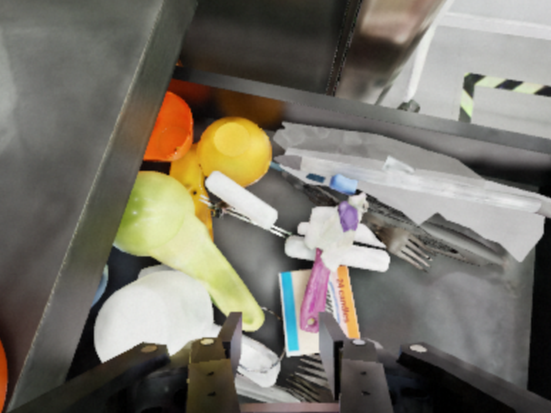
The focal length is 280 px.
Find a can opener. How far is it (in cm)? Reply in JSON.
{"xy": [247, 201], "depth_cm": 24.8}
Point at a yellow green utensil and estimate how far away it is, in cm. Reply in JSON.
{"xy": [180, 245], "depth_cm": 25.3}
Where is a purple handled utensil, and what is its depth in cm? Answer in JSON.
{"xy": [336, 237], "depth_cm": 23.7}
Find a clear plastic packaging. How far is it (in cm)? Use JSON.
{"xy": [483, 195], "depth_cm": 24.1}
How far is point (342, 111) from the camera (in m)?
0.235
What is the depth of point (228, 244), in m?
0.285
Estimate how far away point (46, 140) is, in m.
0.168
